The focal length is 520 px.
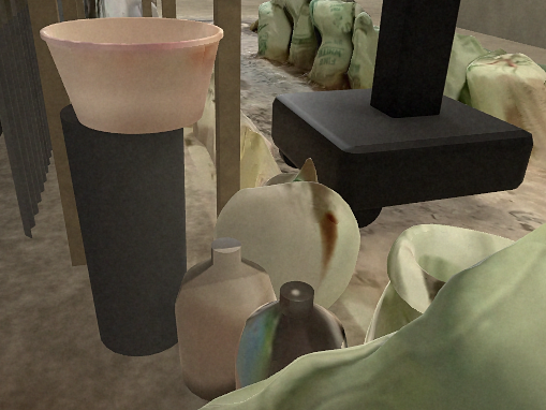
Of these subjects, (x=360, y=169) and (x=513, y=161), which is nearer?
(x=360, y=169)

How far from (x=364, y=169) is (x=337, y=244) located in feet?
1.13

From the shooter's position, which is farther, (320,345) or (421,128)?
(421,128)

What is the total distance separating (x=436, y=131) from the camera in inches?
56.14

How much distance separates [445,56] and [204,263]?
1.00 meters

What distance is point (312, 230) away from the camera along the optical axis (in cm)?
99.6

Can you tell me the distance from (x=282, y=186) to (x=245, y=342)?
0.40m

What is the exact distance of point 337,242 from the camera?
3.319 ft

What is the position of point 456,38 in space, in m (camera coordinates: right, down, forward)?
(0.752, -0.684, 2.173)

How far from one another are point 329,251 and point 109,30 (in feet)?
1.84

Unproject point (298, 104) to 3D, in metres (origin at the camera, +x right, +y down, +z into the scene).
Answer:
(0.079, -0.308, 1.618)

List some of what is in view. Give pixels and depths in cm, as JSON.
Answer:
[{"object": "pink basin", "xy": [124, 54], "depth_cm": 68.8}]

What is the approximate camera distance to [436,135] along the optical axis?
4.573 ft

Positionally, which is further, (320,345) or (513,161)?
(513,161)

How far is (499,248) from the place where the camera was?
86.6cm

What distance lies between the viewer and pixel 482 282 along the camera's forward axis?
399 mm

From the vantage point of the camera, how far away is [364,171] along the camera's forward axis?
4.269 feet

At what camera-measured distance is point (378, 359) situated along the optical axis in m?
0.37
